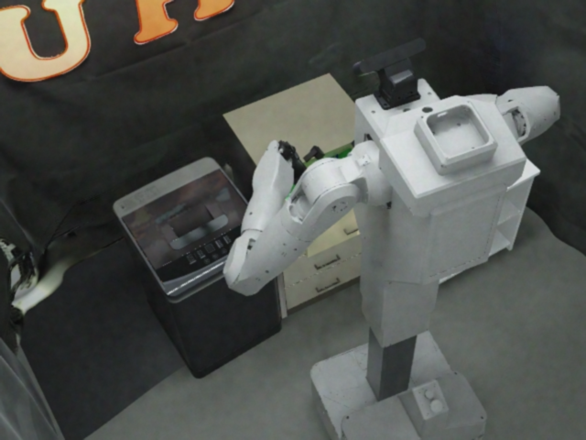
Between the dark washing machine lid @ x=155, y=224 and pixel x=392, y=126, which is at greater depth?
A) pixel x=392, y=126
B) the dark washing machine lid @ x=155, y=224
=> B
How far is the cabinet drawer @ x=340, y=275 from me, looking through this camera?
A) 10.5 feet
B) 6.3 feet
=> A
Is the separation between pixel x=398, y=167 and the camera under 6.9 feet?
A) Yes
B) No
=> A
Depth of pixel x=481, y=364 from the viewer?
A) 19.9 feet
B) 10.0 feet
=> B
Depth of pixel x=262, y=313 from the viewer?
A) 3.7 feet
B) 16.1 feet
C) 9.8 feet
D) 6.0 feet
=> C
Of pixel x=242, y=162 and pixel x=147, y=347, which has the smaller depth?
A) pixel x=147, y=347
B) pixel x=242, y=162
=> B
